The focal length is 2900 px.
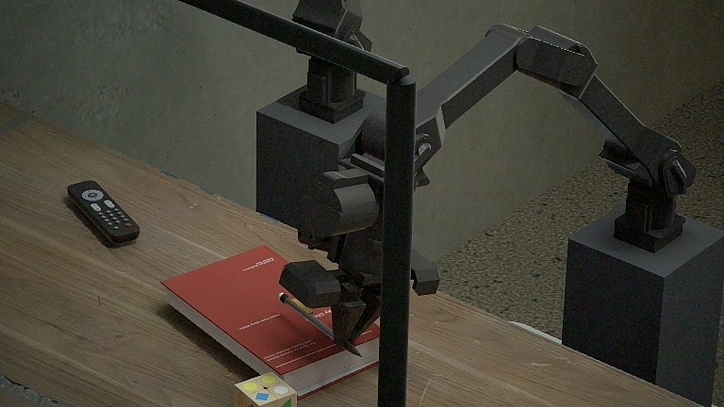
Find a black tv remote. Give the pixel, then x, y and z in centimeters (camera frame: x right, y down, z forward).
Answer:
(89,193), at (-33.4, -1.2, 354.6)

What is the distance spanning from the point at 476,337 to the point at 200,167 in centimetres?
124.9

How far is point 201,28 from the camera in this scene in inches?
172.09

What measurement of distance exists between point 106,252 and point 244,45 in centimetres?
106.1

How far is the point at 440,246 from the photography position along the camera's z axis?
513.2 cm

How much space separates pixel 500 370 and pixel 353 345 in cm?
17.1

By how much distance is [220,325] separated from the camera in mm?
3256

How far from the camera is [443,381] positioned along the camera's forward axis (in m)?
3.236

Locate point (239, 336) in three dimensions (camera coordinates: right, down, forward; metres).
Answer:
(-0.136, 0.149, 3.237)

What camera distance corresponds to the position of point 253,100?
4.538 metres

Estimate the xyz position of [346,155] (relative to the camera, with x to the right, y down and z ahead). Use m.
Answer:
(-0.017, -0.051, 3.095)

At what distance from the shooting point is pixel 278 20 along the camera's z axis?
221.2cm

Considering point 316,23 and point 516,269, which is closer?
point 316,23

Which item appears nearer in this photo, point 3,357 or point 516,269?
point 3,357

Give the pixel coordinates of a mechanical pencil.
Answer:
[287,300]

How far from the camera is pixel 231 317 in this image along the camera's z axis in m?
3.271

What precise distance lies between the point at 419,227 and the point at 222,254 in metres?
1.613

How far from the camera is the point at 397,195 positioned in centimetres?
219.0

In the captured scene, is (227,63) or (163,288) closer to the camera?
(163,288)
